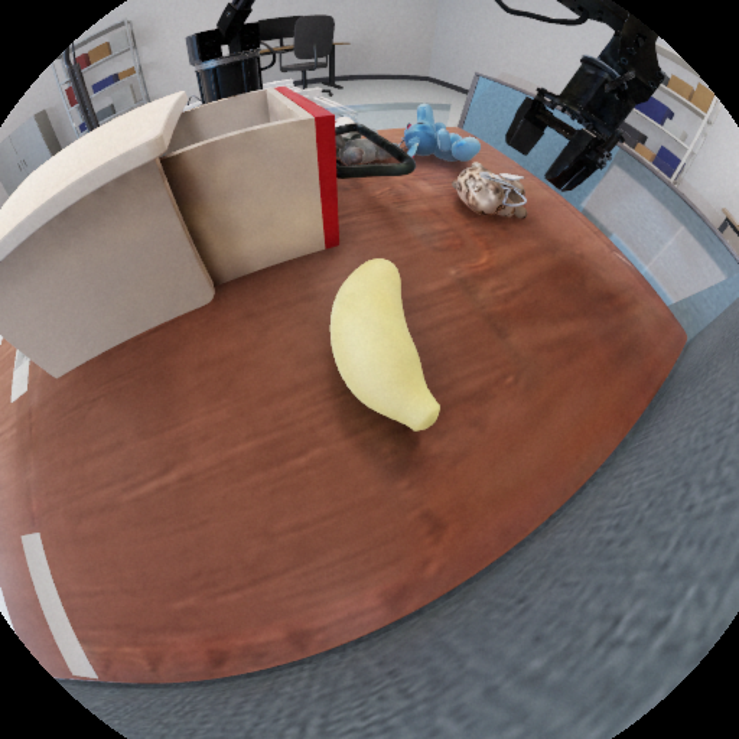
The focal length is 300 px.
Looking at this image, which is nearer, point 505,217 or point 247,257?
point 247,257

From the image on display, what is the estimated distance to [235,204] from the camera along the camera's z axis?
0.12m

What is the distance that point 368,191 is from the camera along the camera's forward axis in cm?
21.4

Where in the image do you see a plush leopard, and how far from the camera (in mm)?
(490, 201), 186 mm

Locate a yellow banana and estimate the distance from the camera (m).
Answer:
[381,344], 0.109 m

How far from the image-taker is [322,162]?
12.5 cm

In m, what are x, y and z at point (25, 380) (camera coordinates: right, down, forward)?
(-0.261, 0.008, 0.123)

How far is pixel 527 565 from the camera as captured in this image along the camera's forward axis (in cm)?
8.9

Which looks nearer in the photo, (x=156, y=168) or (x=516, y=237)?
(x=156, y=168)

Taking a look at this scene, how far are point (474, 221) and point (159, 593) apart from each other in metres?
0.30

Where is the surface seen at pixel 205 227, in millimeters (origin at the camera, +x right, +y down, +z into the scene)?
(-83, -72, 127)

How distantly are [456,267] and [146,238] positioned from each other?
171 millimetres

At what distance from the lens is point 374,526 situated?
4.31 inches

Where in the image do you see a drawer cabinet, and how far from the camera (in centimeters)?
[113, 230], 8.9 centimeters

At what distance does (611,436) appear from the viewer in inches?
5.08

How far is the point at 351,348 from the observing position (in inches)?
4.40

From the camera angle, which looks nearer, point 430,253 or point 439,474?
point 439,474

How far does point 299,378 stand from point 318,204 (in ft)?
0.31

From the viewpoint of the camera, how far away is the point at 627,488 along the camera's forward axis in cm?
8.5

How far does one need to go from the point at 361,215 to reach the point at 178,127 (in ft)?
0.52

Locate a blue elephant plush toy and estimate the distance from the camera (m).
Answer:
(432,139), 0.230 m
